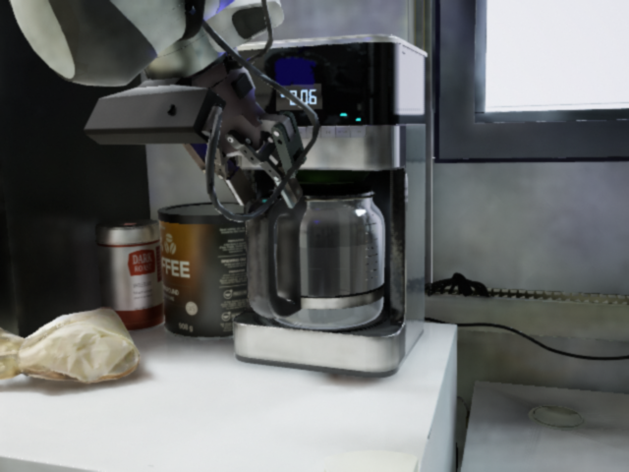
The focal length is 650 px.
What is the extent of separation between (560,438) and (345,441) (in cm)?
40.8

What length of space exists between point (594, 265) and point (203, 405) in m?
0.639

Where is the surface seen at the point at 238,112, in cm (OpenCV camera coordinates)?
(-6.8, -11.1, 57.9)

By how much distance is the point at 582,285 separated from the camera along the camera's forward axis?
98.5 cm

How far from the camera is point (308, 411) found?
24.66 inches

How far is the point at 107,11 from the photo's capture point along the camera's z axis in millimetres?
380

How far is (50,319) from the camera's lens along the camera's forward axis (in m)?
0.830

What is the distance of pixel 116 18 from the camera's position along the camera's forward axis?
38.4 centimetres

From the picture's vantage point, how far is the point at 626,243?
958 mm

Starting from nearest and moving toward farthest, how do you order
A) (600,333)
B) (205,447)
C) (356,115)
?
(205,447)
(356,115)
(600,333)

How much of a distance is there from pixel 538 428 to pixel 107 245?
628 mm

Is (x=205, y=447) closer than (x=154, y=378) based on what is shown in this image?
Yes

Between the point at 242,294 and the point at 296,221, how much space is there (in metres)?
0.187

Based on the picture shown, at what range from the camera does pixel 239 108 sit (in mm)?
578

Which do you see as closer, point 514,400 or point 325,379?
point 325,379

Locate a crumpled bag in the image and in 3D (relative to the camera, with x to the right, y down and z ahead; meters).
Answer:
[71,347], at (-0.260, 0.119, 0.690)

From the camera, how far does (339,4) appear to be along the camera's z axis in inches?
36.38

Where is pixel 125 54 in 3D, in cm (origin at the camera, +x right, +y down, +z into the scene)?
(-11.7, -11.2, 40.0)
